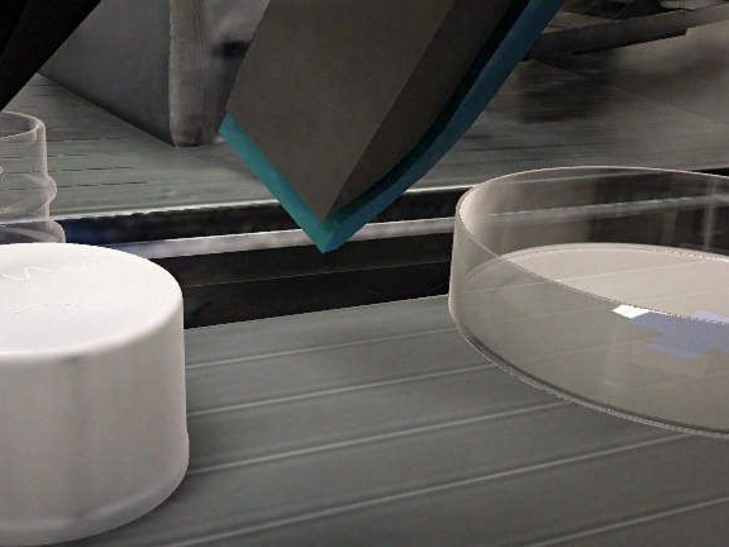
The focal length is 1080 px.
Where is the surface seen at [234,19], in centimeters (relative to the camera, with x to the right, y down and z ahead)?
(-3.7, -7.3, 30.8)

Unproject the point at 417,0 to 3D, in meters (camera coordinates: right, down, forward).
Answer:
(0.006, -0.033, 0.130)

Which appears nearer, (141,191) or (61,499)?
(61,499)

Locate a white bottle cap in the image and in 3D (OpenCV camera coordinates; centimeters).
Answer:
[9,432], at (-4.1, 1.8, 12.3)

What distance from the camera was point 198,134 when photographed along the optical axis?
1.039 feet

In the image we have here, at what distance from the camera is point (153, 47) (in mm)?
310

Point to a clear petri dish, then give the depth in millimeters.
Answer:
(614, 255), 237 millimeters

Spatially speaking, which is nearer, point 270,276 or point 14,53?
point 14,53

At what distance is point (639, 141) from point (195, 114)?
0.15 metres

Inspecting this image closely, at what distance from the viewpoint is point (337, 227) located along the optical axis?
0.510 feet

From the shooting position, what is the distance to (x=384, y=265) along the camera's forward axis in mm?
326

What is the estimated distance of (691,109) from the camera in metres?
0.42

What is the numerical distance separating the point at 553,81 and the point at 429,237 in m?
0.16

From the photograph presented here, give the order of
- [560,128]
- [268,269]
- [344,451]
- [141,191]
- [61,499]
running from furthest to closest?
1. [560,128]
2. [268,269]
3. [141,191]
4. [344,451]
5. [61,499]

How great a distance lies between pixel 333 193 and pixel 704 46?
48.5 centimetres

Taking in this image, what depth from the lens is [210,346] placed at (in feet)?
0.60

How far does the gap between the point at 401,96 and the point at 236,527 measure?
0.191 ft

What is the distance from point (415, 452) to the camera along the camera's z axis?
0.15 m

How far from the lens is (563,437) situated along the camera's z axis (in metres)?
0.16
